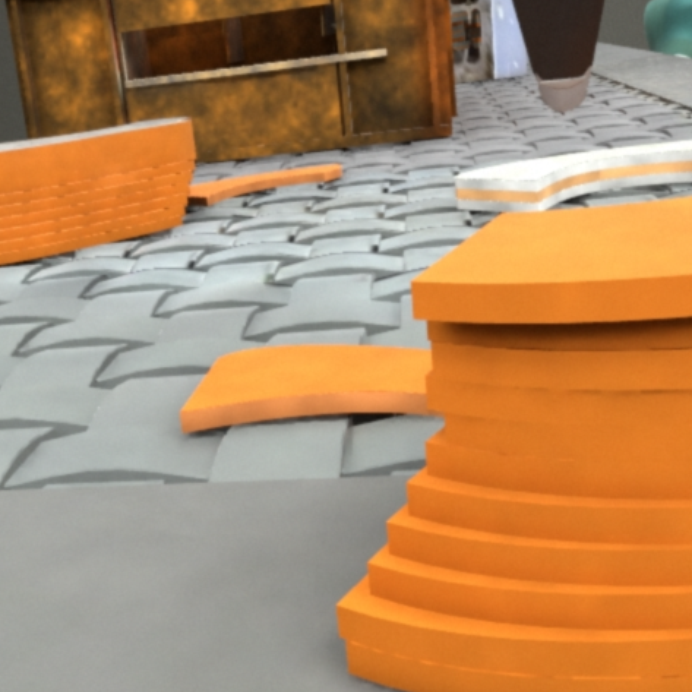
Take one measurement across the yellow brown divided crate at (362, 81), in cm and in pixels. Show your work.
Real size ≈ 27.9 cm
Edges: (19, 89), (450, 26)
Size in the image = √((450 - 19)² + (89 - 26)²) = 436 px
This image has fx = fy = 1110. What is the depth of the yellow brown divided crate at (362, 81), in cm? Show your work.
Distance from the camera = focal length × real size / size in the image = 1110 × 27.9 / 436 = 71.0 cm
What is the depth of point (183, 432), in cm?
22.9
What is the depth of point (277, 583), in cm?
16.2
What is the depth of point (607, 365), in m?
0.119
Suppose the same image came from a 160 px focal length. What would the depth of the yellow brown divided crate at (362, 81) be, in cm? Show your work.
Distance from the camera = focal length × real size / size in the image = 160 × 27.9 / 436 = 10.2 cm
